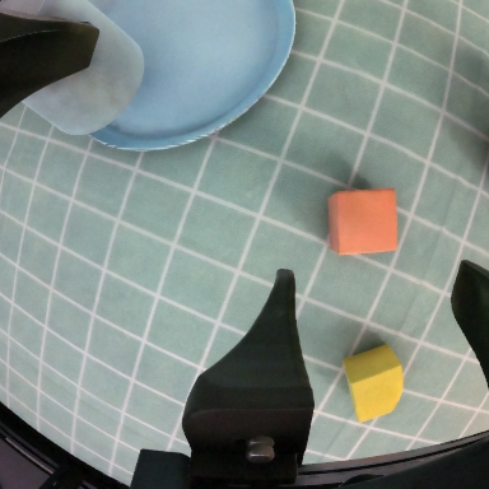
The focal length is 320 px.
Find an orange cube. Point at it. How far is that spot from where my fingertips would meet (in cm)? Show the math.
Where the fingertips would meet: at (379, 281), depth ≈ 11.7 cm
Orange cube: at (352, 224), depth ≈ 16.1 cm
Forward = object depth - fingertip depth = 16.1 - 11.7 = 4.4 cm
Right of the fingertips ≈ 0.4 cm
Down from the fingertips ≈ -2.5 cm
Distance = sqrt(forward^2 + right^2 + down^2) = sqrt(4.4^2 + 0.4^2 + (-2.5)^2) = 5.1 cm
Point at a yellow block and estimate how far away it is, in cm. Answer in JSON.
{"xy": [366, 375], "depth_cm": 17.0}
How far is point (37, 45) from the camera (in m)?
0.086
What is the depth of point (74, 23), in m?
0.093
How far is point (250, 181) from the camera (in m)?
0.201
